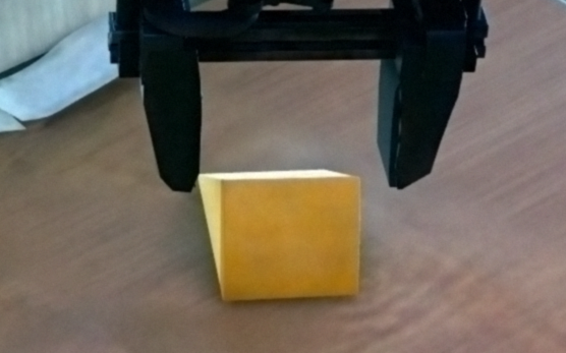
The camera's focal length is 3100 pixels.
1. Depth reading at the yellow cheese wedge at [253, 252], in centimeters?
82.7
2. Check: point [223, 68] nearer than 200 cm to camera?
Yes
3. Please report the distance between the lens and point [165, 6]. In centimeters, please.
79.5
